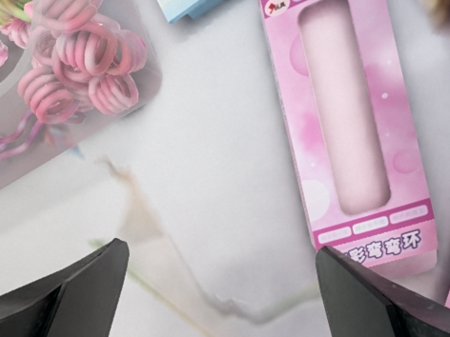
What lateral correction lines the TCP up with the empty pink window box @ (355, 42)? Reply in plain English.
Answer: For the empty pink window box @ (355, 42): 88 millimeters to the right.
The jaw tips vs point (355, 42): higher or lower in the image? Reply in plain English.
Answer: In the image, the jaw tips appear lower than point (355, 42).
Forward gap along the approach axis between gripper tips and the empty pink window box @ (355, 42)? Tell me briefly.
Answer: 137 millimeters from the fingertips.
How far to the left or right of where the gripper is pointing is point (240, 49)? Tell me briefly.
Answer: Something like 14 millimeters to the right.
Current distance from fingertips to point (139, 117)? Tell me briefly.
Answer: approx 197 millimeters
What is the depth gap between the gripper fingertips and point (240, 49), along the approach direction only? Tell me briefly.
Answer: Looks like 181 millimeters.
